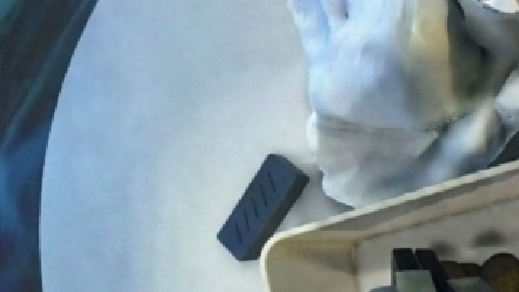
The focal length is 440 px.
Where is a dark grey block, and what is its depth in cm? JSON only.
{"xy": [283, 175], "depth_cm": 49.7}
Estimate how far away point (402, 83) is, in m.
0.257
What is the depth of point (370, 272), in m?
0.472
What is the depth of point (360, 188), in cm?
42.5
